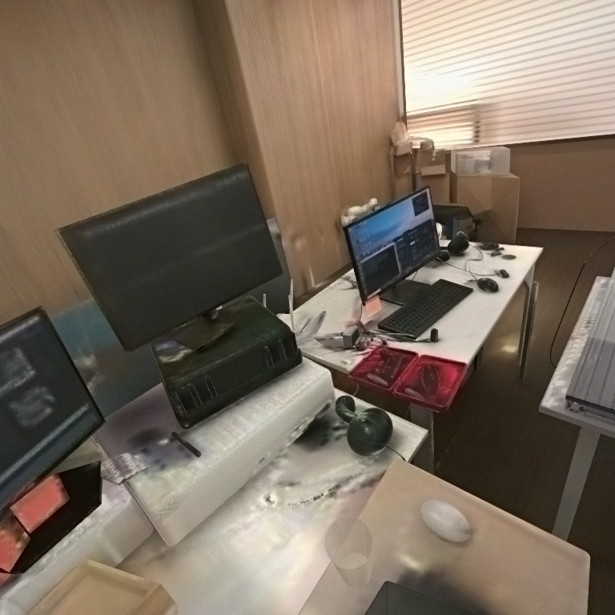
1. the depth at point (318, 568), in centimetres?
67.1 cm
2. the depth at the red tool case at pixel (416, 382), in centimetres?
104.0 cm
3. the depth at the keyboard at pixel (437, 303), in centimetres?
138.5 cm
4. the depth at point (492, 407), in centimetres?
177.0 cm
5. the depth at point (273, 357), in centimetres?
95.4 cm
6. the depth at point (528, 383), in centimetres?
186.4 cm
